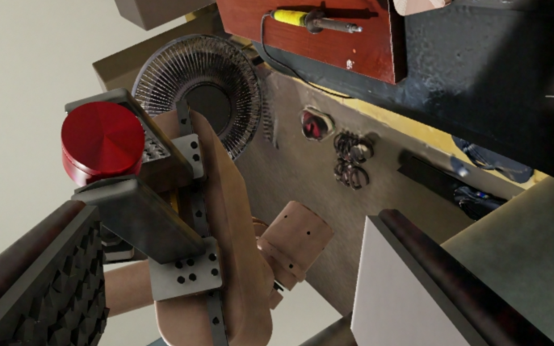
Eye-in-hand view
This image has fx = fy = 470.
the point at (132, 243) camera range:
0.209 m
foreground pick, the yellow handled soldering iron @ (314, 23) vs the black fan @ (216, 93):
the yellow handled soldering iron
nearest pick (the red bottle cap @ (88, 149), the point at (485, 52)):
the red bottle cap @ (88, 149)
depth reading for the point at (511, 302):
0.537 m
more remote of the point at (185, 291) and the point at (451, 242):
the point at (451, 242)
